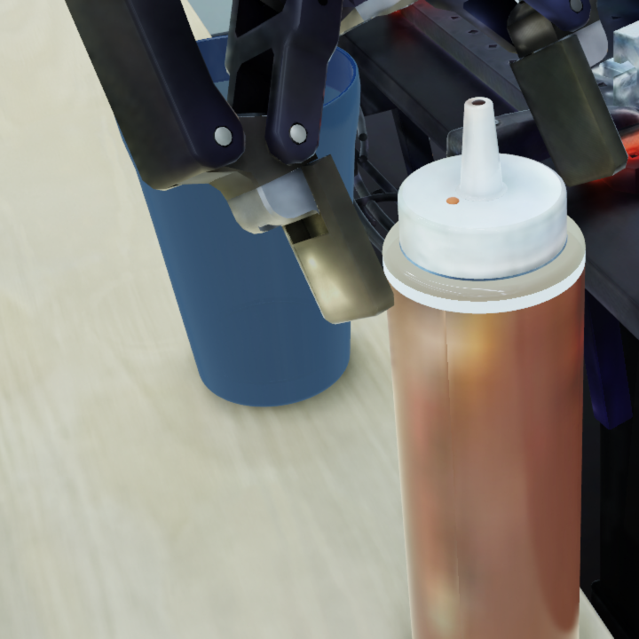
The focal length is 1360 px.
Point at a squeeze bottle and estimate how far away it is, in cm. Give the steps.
Location: (461, 412)
Opposite edges: (395, 427), (581, 427)
Span in pixels = 581 - 395 = 186 px
Actual span ≈ 4.7 cm
Depth = focal length × actual span / span in pixels = 1360 × 4.7 / 186 = 34.4 cm
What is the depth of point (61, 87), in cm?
78.2
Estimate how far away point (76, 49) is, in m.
0.831
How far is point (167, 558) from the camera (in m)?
0.443
